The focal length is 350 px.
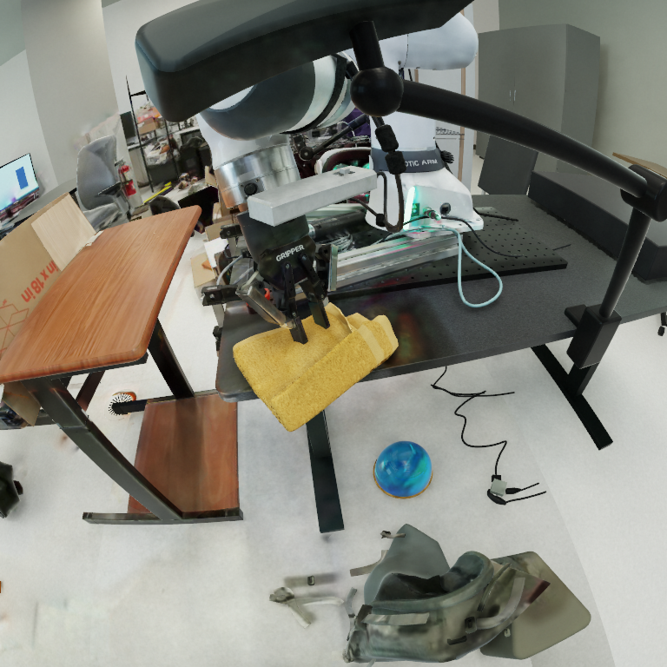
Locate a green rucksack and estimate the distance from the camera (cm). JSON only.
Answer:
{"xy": [422, 604], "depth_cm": 40.2}

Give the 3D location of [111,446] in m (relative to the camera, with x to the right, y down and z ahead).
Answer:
(-0.484, 0.247, 0.618)

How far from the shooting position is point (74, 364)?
40.4cm

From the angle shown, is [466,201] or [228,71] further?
[466,201]

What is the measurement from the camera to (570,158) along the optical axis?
0.151m

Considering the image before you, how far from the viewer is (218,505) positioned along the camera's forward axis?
0.911 metres

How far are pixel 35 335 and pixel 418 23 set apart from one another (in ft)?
2.276

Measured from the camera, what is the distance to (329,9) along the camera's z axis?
0.088 metres

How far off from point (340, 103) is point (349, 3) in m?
0.185

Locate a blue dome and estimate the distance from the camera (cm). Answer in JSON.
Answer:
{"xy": [402, 473], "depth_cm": 91.2}

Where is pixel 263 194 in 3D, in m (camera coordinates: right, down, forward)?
(-0.060, -0.120, 0.277)

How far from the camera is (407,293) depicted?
0.532 metres

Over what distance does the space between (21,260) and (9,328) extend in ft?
0.558

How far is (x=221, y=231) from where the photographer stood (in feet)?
2.316

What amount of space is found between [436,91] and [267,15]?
84 mm

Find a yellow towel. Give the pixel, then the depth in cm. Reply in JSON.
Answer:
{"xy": [318, 363], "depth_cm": 36.2}

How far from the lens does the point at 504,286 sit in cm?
53.4

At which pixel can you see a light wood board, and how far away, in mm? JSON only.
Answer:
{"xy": [71, 235], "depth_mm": 717}

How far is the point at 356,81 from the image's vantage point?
4.84 inches

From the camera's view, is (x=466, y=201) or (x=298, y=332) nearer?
(x=298, y=332)

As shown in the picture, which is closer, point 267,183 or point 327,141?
point 267,183
